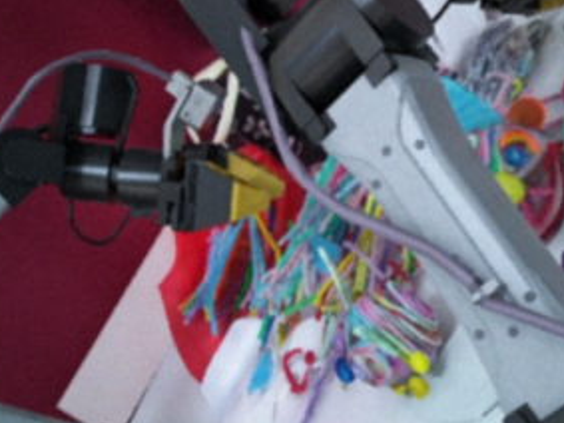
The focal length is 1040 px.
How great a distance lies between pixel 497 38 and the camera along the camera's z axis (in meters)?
1.129

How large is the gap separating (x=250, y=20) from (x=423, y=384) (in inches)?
16.91

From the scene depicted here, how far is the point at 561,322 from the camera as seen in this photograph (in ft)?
1.579

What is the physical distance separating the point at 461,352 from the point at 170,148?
313mm

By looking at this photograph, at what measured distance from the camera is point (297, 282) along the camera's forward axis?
3.863 feet

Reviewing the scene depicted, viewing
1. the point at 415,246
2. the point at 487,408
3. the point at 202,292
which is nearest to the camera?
the point at 415,246

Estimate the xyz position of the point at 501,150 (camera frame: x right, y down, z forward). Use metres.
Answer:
(0.180, -0.050, 0.871)

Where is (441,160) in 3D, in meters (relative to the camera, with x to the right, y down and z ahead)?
(0.080, -0.025, 0.527)

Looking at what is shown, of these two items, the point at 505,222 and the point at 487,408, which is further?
the point at 487,408

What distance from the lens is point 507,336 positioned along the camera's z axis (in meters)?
0.503

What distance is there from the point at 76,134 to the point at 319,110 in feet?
1.567

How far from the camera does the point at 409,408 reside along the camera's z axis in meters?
0.908

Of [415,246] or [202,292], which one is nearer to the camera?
[415,246]

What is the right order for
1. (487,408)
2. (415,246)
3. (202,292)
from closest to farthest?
(415,246) < (487,408) < (202,292)

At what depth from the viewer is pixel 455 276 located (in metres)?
0.508

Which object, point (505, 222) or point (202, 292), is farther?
point (202, 292)

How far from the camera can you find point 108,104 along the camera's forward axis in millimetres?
961

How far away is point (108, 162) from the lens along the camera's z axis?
953mm

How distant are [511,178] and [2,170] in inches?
17.28

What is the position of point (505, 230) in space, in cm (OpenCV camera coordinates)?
(10.9, 0.9, 51.4)

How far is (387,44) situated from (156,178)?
44.2 centimetres

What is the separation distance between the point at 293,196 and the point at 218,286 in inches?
7.57

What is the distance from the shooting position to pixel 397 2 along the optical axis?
563 mm
